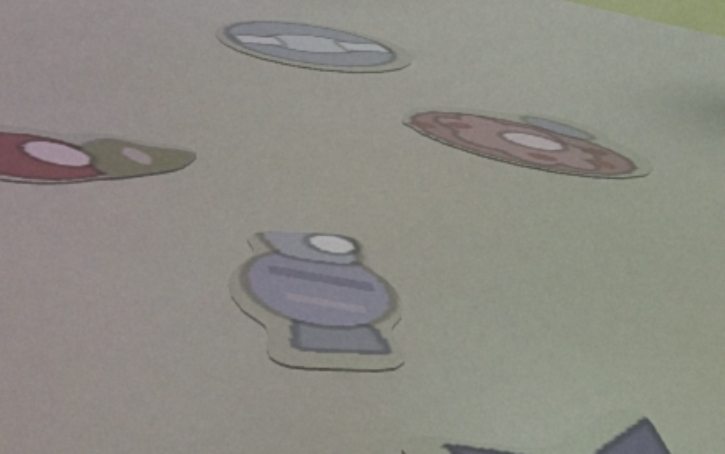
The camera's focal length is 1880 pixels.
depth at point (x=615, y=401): 14.1 cm
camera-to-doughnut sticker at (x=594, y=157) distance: 19.8 cm
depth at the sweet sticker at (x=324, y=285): 15.6 cm
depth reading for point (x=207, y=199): 17.3 cm
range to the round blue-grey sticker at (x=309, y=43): 23.1 cm
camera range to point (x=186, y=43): 22.5 cm
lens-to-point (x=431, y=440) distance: 13.2 cm
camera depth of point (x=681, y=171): 19.7 cm
